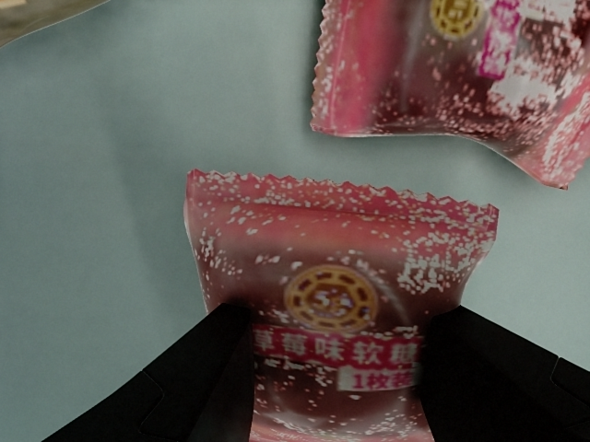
Operator: Distance of point (259,366) from camera < 3 inches? Yes or no?
Robot: no
Operator: Find the distance between point (548,158) and point (259,366). [inches] Roughly is fine.
Robot: 3
Operator: How far is point (443,247) from point (154,287)? [inches] Roughly is fine.
Robot: 4
Operator: What distance is point (204,274) from the camera at? [inches] Roughly is fine.
Robot: 4
Operator: Please determine how far apart point (132,192) and point (335,214) are. [inches] Roughly is fine.
Robot: 3
Operator: Which is farther from the spot the photo was taken from, point (335,214) or point (154,287)?
Robot: point (154,287)
